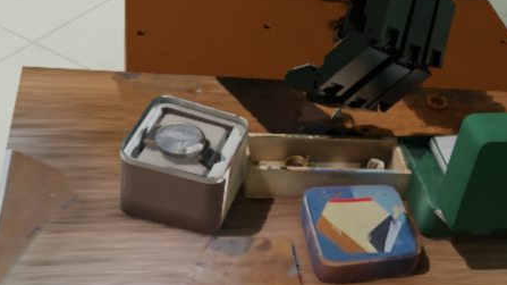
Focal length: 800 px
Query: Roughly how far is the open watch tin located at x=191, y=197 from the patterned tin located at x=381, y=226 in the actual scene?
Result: 16 centimetres
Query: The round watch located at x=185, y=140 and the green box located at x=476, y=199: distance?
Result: 24 centimetres
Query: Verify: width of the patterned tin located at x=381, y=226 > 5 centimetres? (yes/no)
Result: Yes
